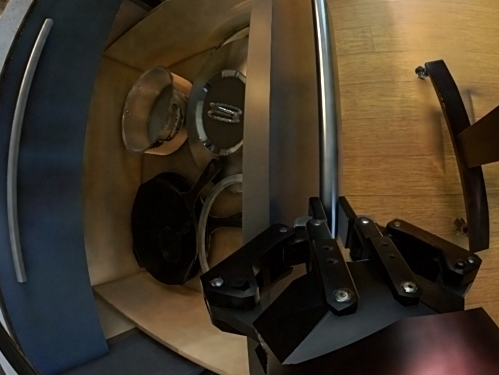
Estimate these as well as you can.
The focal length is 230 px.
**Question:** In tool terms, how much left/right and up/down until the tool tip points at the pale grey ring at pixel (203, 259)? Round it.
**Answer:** 19 centimeters to the left, then 22 centimeters down.

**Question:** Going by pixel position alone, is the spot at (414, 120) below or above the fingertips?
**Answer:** Above.

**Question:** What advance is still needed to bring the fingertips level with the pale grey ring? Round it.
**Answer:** Approx. 21 centimeters.

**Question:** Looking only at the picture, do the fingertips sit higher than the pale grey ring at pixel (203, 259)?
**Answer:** Yes.

